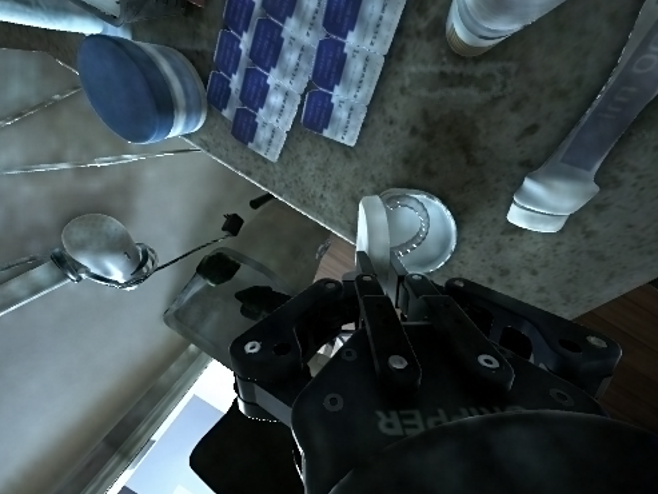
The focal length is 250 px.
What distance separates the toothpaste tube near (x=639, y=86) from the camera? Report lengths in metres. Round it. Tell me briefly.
It's about 0.13 m away.
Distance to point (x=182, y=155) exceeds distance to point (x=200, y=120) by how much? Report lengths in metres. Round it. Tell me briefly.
Point (x=182, y=155) is farther by 0.27 m.
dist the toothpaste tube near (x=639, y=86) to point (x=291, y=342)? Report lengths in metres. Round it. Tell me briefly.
Looks like 0.21 m.
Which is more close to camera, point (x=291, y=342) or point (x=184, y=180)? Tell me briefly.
Point (x=291, y=342), it seems.
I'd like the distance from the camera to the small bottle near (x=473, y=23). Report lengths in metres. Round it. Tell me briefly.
Roughly 0.09 m.
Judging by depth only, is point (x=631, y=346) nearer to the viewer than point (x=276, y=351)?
no
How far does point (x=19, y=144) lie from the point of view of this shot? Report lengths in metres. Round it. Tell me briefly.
It's roughly 0.27 m from the lens.
